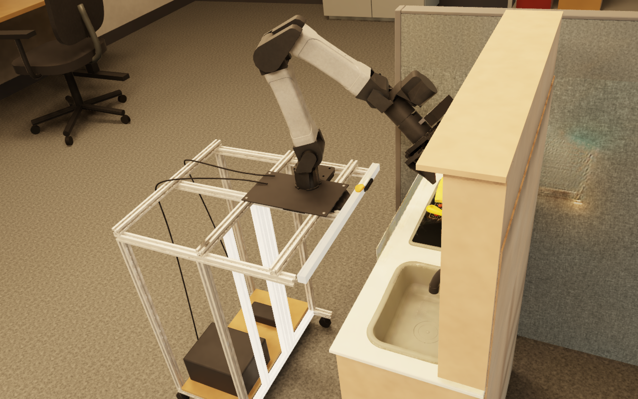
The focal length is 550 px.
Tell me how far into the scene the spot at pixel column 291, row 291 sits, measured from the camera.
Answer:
2.13 m
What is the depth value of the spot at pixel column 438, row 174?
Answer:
1.46 m
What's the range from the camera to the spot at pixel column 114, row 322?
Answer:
2.09 m
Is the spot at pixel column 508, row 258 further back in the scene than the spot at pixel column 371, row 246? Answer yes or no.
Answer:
No
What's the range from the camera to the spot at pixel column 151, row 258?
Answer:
2.39 m
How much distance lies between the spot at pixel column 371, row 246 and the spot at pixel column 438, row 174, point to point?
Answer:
0.88 m
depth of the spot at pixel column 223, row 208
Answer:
2.64 m
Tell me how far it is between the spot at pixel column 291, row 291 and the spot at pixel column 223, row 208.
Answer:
0.69 m
